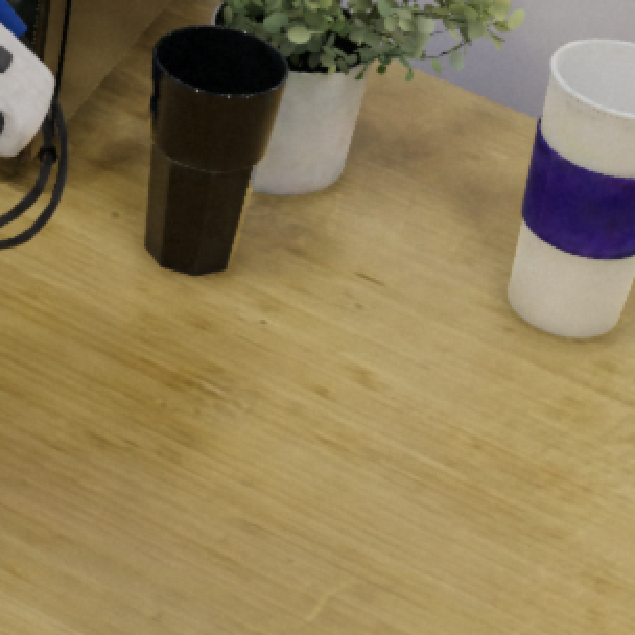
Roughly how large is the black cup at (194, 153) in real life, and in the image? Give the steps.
Actual size: about 14.4 cm
Endpoints: (164, 266), (230, 27)
Size in pixels = sqrt((230 - 164)^2 + (266 - 27)^2) = 248 px
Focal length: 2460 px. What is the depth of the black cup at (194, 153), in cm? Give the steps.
Depth = focal length * actual size / size in pixels = 2460 * 14.4 / 248 = 142.8 cm
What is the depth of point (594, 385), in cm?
141.9
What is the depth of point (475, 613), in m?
1.25
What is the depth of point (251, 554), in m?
1.25
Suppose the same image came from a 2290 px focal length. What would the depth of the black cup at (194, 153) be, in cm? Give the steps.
Depth = focal length * actual size / size in pixels = 2290 * 14.4 / 248 = 133.0 cm
